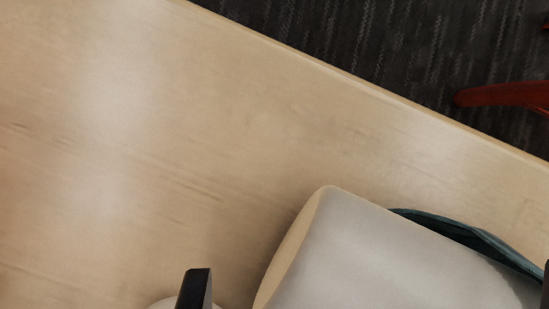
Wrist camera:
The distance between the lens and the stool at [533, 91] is 1046 mm.
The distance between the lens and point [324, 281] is 255 mm.
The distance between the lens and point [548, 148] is 1381 mm.
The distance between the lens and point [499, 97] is 1161 mm.
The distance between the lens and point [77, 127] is 319 mm.
